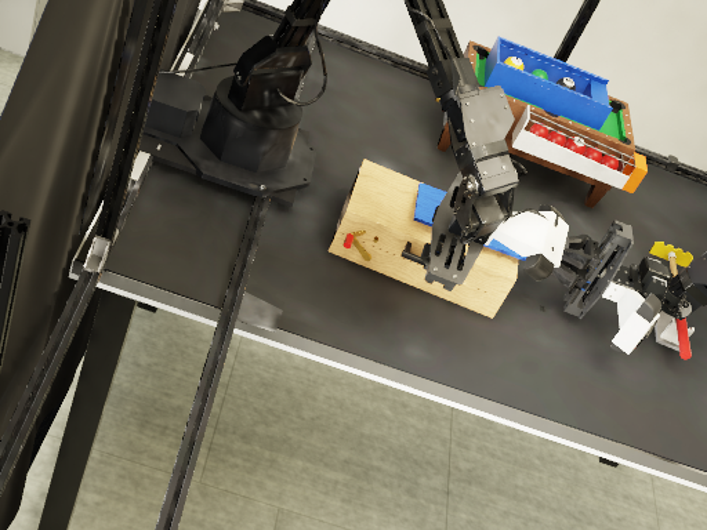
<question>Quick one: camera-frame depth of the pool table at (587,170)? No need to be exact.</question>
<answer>The distance from the camera to the pool table at (587,170) is 5 feet.</answer>
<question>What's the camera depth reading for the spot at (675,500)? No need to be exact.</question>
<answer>The spot at (675,500) appears at a camera distance of 8 feet.</answer>
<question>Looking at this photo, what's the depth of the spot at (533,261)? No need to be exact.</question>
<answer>Seen from the camera, the spot at (533,261) lies at a depth of 4 feet.</answer>
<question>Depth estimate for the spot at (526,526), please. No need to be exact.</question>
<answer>The distance from the camera to the spot at (526,526) is 7 feet.</answer>
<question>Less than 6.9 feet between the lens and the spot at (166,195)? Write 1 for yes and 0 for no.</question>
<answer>1</answer>
